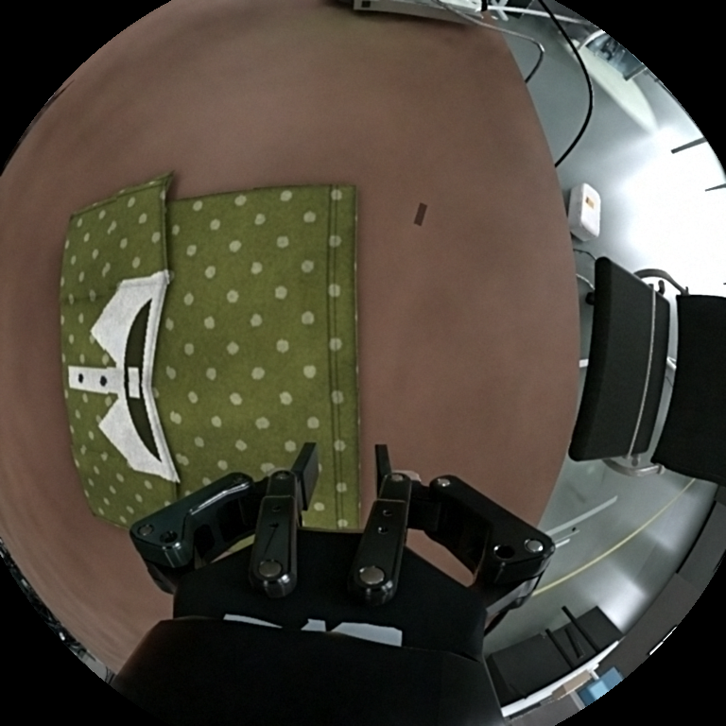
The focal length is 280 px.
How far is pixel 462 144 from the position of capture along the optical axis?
18.1 centimetres

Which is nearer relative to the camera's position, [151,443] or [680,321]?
[151,443]

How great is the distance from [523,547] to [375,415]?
0.484ft

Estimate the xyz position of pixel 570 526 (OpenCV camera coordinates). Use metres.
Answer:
(1.234, 0.970, 1.163)

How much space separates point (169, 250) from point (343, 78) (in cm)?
21.4

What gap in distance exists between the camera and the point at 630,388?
0.508 metres

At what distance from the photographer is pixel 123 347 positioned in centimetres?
16.7

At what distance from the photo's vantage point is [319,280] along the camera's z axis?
0.182 metres

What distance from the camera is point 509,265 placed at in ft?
0.648

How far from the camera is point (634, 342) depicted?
0.495m

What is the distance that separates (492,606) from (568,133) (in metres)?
1.879

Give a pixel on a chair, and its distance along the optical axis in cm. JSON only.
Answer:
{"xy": [630, 317], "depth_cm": 48.7}

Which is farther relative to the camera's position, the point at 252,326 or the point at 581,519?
the point at 581,519

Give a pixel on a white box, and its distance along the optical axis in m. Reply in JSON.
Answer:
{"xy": [586, 220], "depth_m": 0.843}

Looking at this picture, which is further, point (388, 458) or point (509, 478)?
point (509, 478)

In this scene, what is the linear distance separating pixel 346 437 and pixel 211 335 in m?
0.121

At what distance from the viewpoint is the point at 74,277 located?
0.490ft

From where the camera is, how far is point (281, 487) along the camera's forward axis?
0.331ft

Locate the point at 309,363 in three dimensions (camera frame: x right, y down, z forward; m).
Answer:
(-0.036, 0.000, 0.188)
